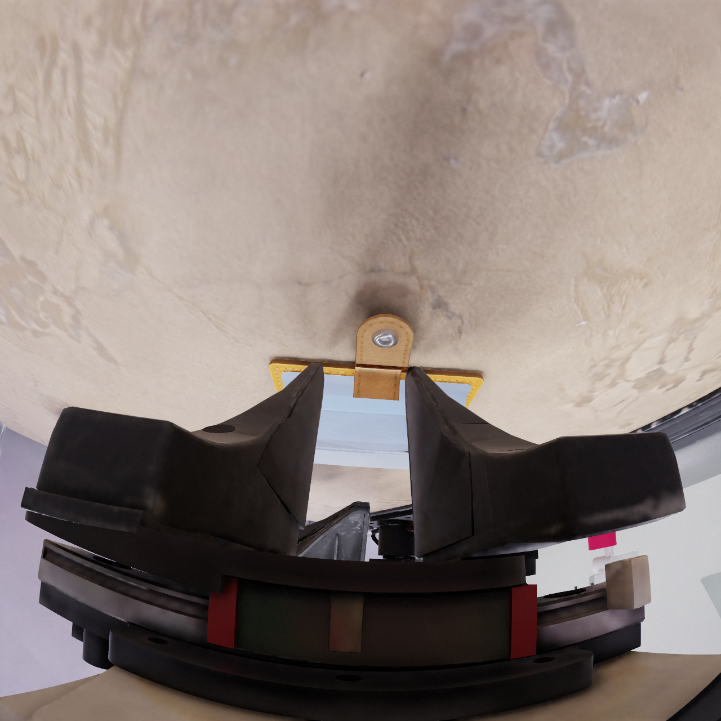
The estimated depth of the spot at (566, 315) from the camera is 5.0 in.
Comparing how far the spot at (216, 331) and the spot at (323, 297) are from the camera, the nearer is the spot at (323, 297).
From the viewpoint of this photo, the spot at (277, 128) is 2.9 in away.
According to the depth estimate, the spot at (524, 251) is 4.1 in from the camera.
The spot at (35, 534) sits 16.9 in from the camera.
